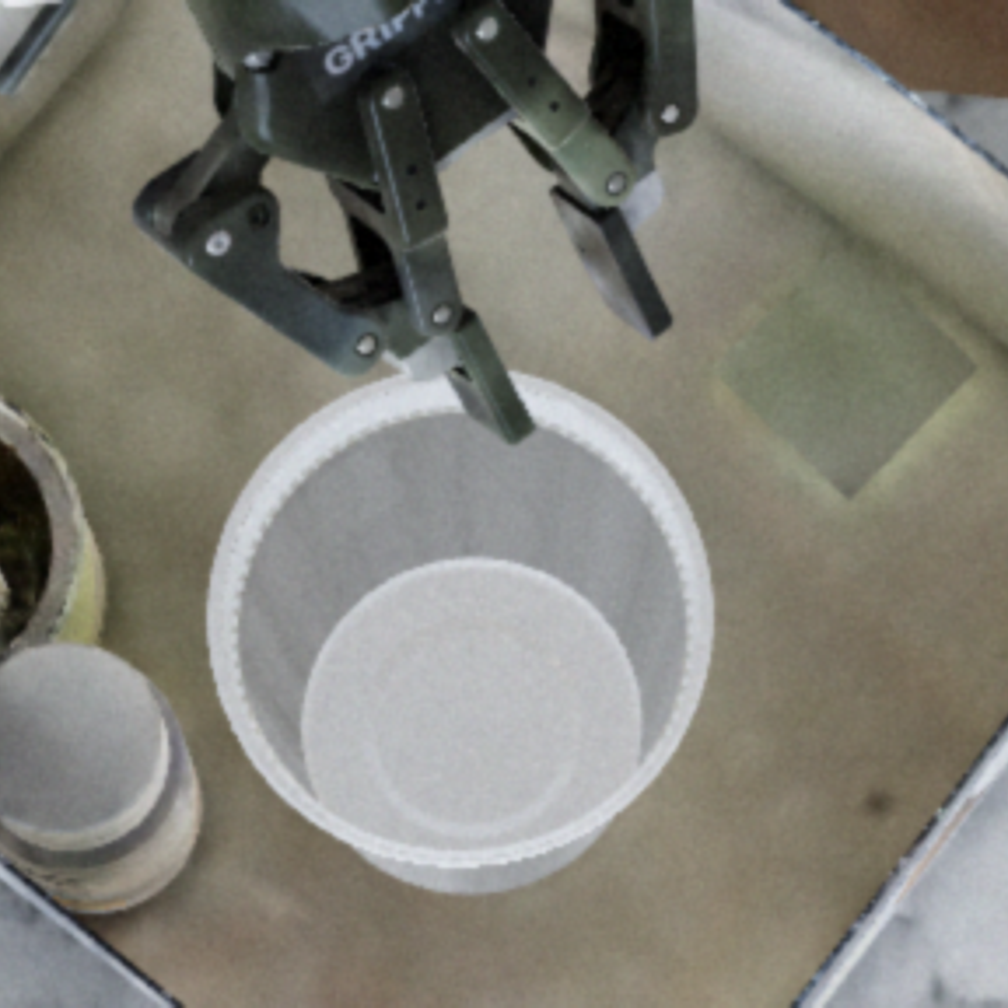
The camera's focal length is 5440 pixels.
estimated depth of the clear cup at x=393, y=705: 1.37 metres.
grip width for the note at x=859, y=379: 0.05 metres.
the note at x=859, y=379 distance from lens: 1.39 metres.
